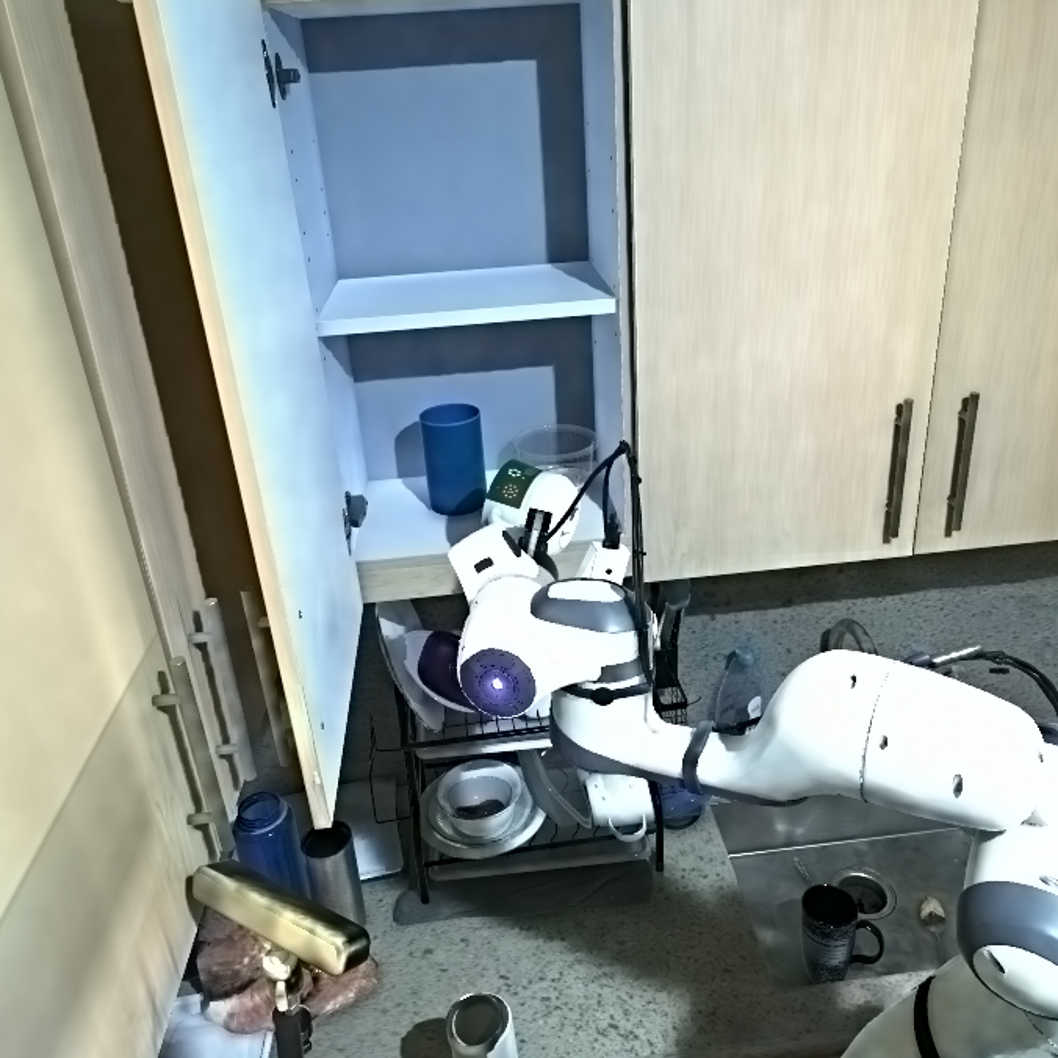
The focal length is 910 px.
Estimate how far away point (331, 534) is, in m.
1.075
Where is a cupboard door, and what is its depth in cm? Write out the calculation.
Pixel: (809, 442)
Edges: (632, 267), (946, 260)
Size in pixels = sqrt((946 - 632)**2 + (267 - 260)**2) = 314 px
Actual size ~ 40.2 cm
Depth = focal length * actual size / size in pixels = 910 * 40.2 / 314 = 116.5 cm
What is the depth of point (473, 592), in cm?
91.7
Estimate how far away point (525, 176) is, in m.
1.347
